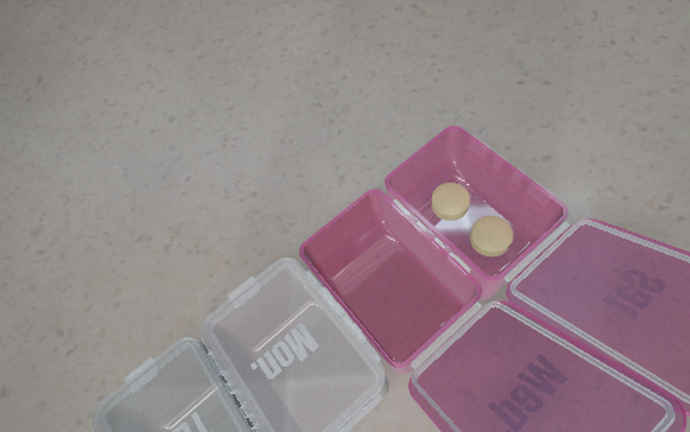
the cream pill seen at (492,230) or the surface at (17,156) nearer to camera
the cream pill seen at (492,230)
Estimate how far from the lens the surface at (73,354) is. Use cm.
~12 cm
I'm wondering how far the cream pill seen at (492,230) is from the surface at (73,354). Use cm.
~13 cm
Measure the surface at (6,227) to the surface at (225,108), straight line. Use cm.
~9 cm
